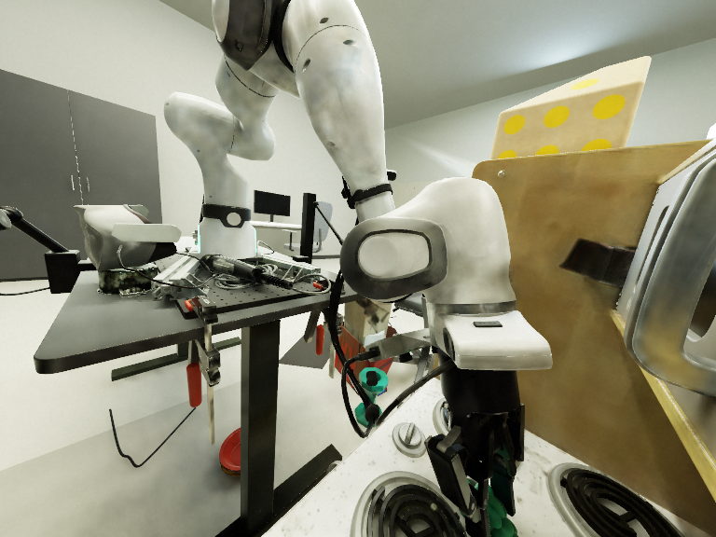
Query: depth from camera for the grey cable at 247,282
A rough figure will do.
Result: About 0.52 m.
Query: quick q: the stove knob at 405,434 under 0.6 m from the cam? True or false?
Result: True.
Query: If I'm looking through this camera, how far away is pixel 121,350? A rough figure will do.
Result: Maybe 0.29 m.
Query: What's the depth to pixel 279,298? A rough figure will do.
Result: 0.48 m, roughly.
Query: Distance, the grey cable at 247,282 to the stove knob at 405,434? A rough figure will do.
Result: Roughly 0.43 m.
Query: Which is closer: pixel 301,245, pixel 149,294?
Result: Pixel 149,294 is in front.
